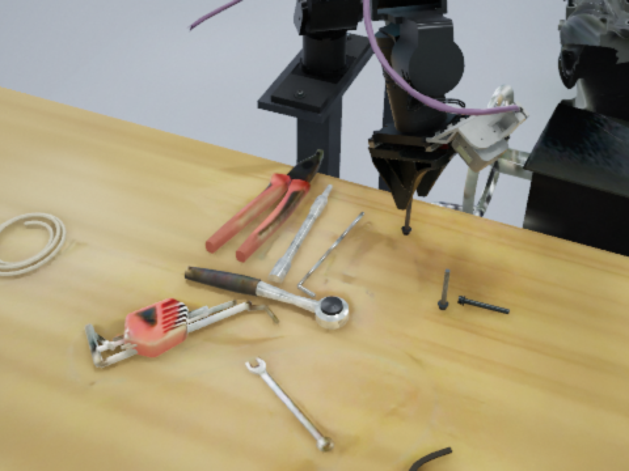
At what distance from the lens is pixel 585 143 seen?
1.225 m

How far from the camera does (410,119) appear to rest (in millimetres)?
1058

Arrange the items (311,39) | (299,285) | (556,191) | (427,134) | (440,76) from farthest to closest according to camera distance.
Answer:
(311,39), (556,191), (299,285), (427,134), (440,76)

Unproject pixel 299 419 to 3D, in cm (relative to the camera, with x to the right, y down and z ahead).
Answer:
(-1.4, 17.7, 97.0)

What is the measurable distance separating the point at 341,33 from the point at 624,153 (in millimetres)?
429

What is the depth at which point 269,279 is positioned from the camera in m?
1.125

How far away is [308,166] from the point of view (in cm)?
127.0

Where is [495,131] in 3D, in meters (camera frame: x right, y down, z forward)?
(0.182, -0.105, 1.014)

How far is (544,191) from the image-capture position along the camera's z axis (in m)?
1.204

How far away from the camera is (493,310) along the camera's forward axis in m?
1.090

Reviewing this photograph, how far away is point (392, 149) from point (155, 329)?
31.3cm

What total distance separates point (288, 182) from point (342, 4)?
26.4 cm

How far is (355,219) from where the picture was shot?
120.3 centimetres

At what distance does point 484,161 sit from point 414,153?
94mm

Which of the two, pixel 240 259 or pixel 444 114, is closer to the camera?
pixel 444 114

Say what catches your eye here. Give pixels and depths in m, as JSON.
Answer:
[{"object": "beige coiled cable", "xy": [5, 224], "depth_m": 1.178}, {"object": "silver combination wrench", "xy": [299, 414], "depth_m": 0.975}, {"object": "black handled ratchet", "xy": [326, 308], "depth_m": 1.062}]

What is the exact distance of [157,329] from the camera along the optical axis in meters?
1.040

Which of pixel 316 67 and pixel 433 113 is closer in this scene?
pixel 433 113
